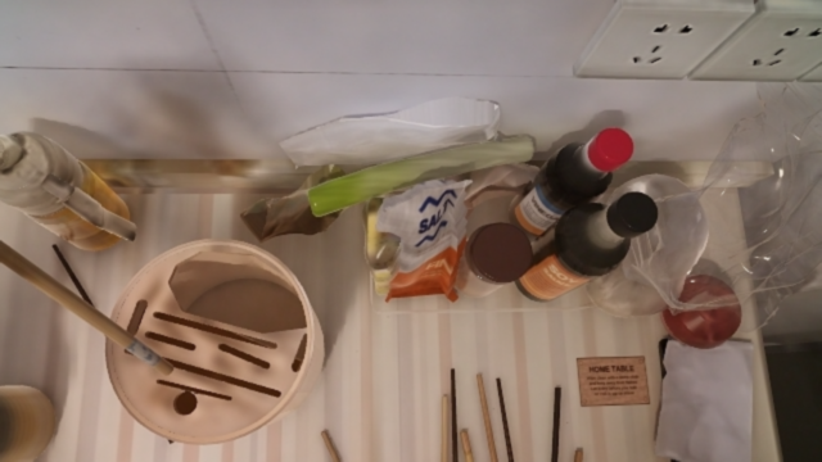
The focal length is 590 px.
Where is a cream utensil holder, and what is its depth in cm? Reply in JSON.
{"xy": [224, 309], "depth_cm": 59.8}
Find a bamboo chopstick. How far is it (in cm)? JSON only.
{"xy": [91, 315], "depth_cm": 29.8}
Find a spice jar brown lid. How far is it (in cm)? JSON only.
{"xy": [496, 267], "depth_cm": 54.2}
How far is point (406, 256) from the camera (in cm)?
53.5
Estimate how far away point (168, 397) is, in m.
0.425
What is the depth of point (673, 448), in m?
0.618
